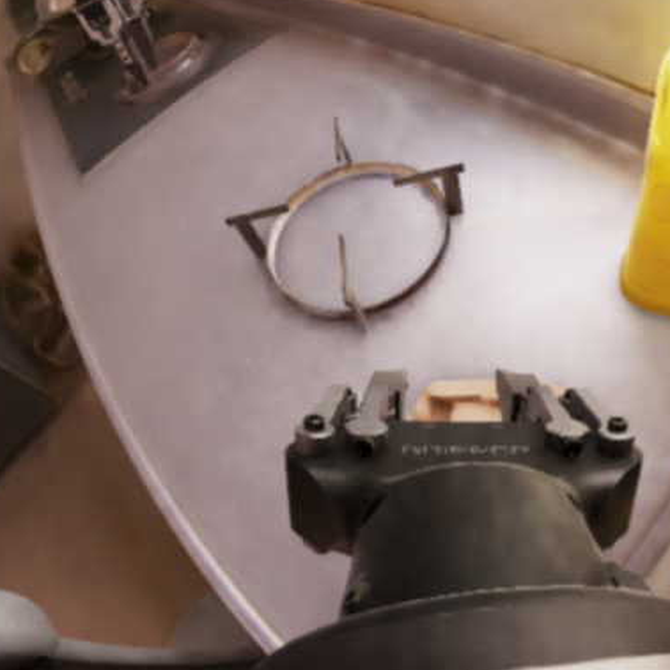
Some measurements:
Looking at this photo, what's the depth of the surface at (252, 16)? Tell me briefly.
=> Maybe 820 mm.
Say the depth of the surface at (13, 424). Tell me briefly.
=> The camera is 1434 mm from the surface at (13, 424).
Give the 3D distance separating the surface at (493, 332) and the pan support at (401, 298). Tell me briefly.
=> That's roughly 84 mm.
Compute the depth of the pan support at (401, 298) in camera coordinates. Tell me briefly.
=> The depth is 416 mm.
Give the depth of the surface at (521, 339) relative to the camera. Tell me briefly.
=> I'd say 375 mm.
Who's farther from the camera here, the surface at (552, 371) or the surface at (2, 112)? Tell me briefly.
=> The surface at (2, 112) is further.
